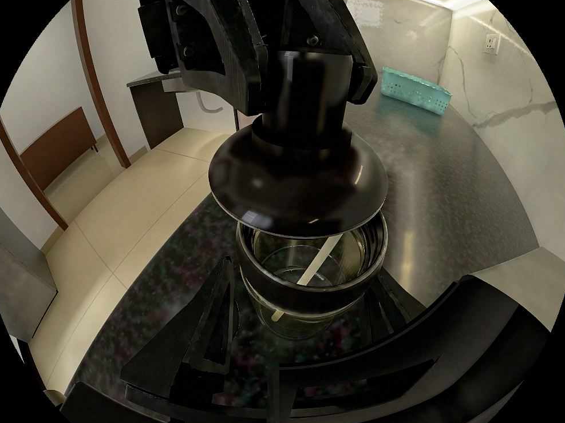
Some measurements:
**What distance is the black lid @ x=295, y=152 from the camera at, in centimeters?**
4.4 cm

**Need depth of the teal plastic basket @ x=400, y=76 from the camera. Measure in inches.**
19.1 in

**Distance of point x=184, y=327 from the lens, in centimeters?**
6.1 cm

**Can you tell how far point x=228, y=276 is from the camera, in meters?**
0.100 m

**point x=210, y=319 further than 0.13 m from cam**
no

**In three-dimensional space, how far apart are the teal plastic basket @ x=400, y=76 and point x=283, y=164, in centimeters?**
72.0 cm

